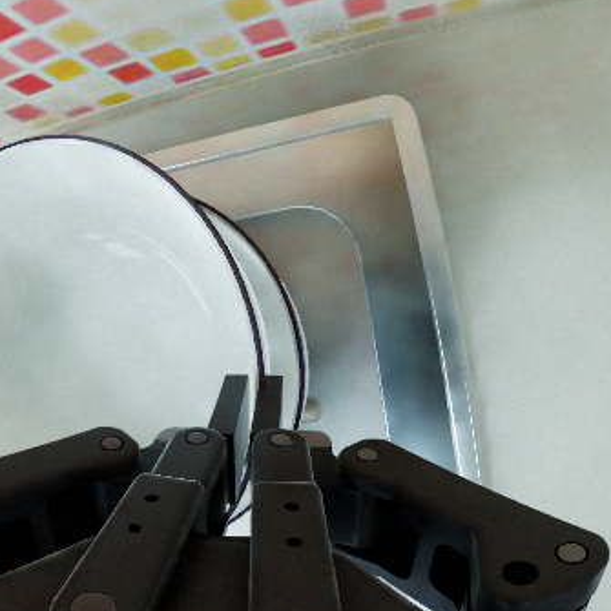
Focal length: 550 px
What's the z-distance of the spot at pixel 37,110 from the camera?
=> 0.272 meters.
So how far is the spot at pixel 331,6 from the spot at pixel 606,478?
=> 0.265 meters.
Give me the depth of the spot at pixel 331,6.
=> 0.220 meters.
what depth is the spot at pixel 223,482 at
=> 0.121 meters.
